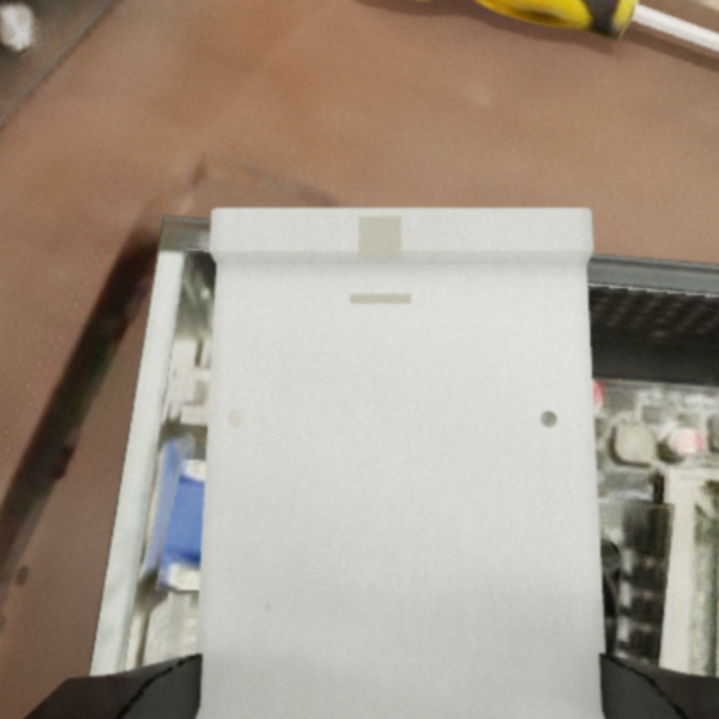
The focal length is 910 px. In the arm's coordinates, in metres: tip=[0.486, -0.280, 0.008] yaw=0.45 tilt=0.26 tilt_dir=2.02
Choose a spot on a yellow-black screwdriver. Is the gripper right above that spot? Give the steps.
Yellow-black screwdriver: pixel (599, 18)
Spot straight below the gripper: (399, 655)
Error right in the picture ≈ 0.060 m
Error up in the picture ≈ 0.184 m
Picture right, in the arm's axes = (cos(yaw), sin(yaw)) = (cos(0.45), sin(0.45)) = (0.900, 0.435)
Picture up, in the arm's axes = (-sin(yaw), cos(yaw)) = (-0.435, 0.900)
Move = error right · picture right + error up · picture up = 0.060 · (0.900, 0.435) + 0.184 · (-0.435, 0.900) = (-0.026, 0.192) m
Target = tip + move = (0.486, -0.280) + (-0.026, 0.192) = (0.460, -0.088) m
Distance to move = √((-0.026)² + 0.192²) = 0.194 m
Lined up (within 0.02 m)? 0.194 ≥ 0.02, so no
